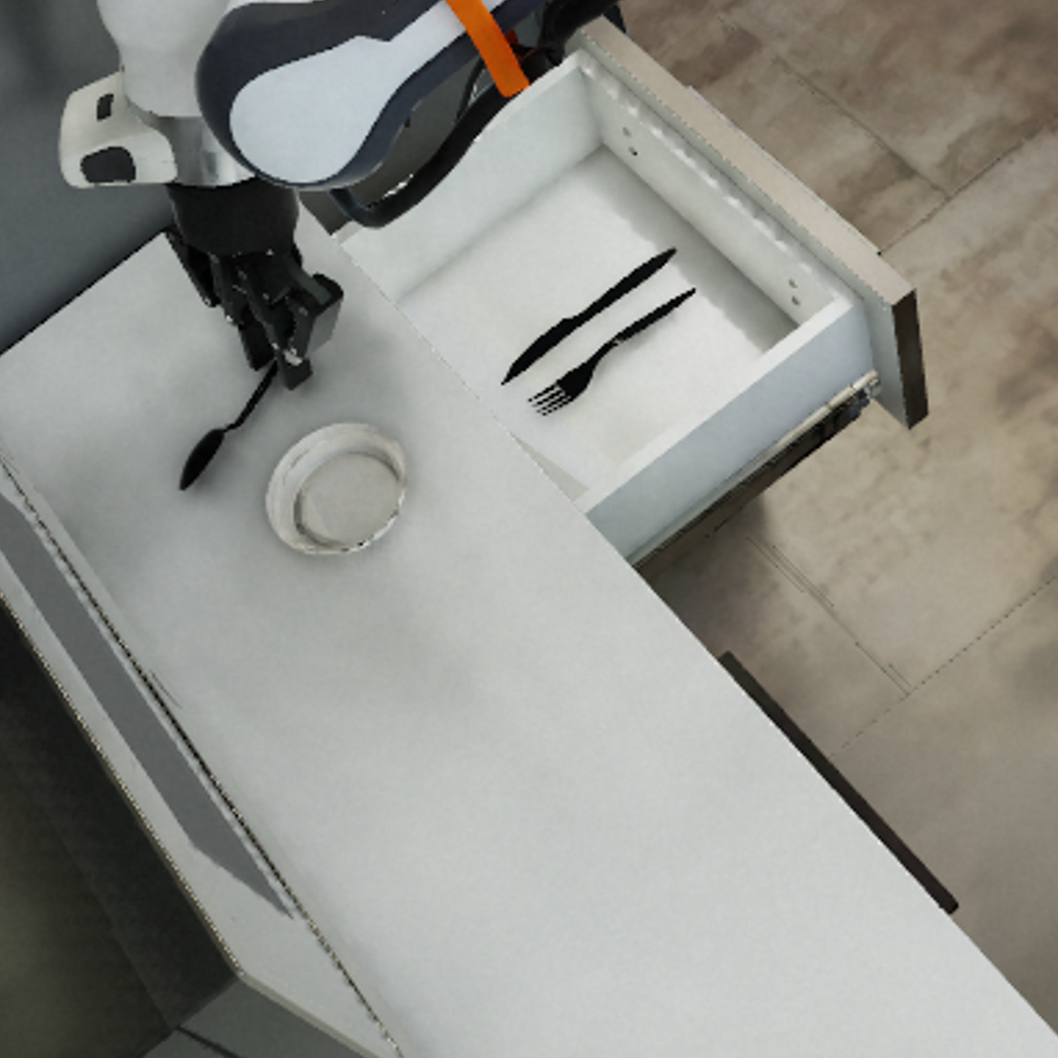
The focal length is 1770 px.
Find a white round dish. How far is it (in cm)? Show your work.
Position in the image: (347, 497)
Endpoints: (269, 488), (407, 488)
Size in the image = 407 - 269 = 138 px
True size: about 8.8 cm
Distance = focal length * true size / size in the image = 1770 * 8.8 / 138 = 112.9 cm
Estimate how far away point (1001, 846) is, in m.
1.790
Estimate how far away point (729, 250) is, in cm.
128.5
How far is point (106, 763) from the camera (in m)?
0.724
